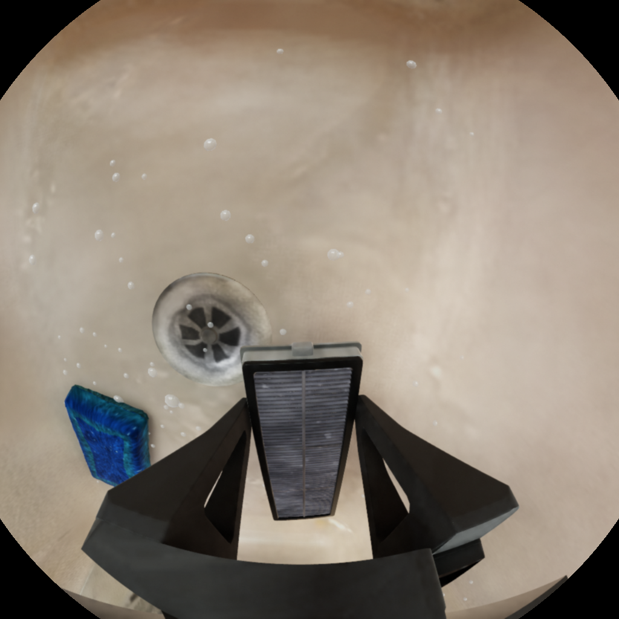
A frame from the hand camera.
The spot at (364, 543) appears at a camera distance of 16 centimetres.
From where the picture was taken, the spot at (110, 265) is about 11 centimetres away.
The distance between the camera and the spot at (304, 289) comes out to 13 centimetres.
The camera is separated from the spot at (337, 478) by 13 centimetres.
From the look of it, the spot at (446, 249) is 11 centimetres from the camera.
